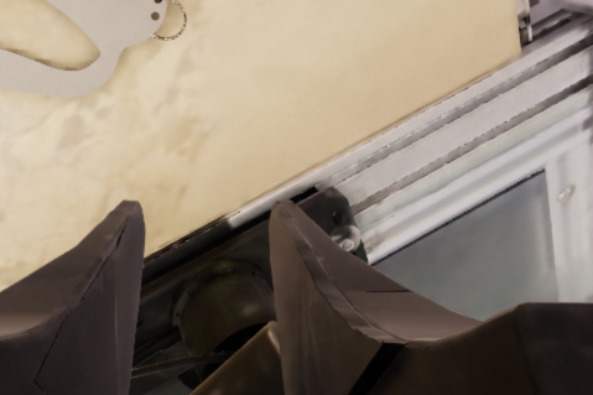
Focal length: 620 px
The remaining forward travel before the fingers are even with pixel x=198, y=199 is 12.7 centimeters.
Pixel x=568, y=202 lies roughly 42.4 centimeters from the fingertips.
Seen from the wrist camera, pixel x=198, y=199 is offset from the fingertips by 1.0 centimeters left.
